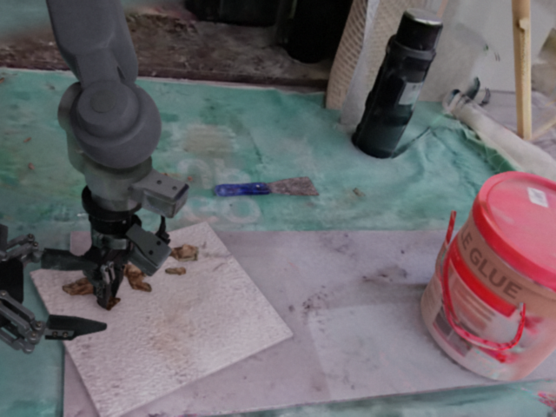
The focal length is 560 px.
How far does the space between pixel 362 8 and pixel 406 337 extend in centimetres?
78.9

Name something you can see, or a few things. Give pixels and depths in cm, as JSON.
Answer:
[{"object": "black vacuum flask", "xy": [406, 58], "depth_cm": 115.7}, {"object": "blue handled putty knife", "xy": [251, 189], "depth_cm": 109.5}, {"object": "red lidded bucket", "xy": [505, 315], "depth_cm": 78.0}]

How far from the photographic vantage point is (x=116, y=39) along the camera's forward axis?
606mm

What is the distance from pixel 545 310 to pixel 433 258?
1.076 feet

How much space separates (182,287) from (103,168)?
0.965ft

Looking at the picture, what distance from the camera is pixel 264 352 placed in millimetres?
819

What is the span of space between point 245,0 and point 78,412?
1333 millimetres

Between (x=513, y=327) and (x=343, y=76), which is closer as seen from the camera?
(x=513, y=327)

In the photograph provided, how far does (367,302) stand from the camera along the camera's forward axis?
0.94 m

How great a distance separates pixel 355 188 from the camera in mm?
1199

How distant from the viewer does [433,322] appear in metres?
0.89

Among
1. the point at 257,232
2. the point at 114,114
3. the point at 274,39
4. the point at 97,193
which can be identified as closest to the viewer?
the point at 114,114

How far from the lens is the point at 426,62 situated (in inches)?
45.82

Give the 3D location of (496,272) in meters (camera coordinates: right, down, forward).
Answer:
(0.299, 0.087, 0.762)

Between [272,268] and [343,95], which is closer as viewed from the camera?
[272,268]

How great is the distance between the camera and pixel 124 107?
0.57 metres

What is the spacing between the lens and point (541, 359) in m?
0.84

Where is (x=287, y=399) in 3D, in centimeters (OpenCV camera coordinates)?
(1.4, 26.3, 76.9)
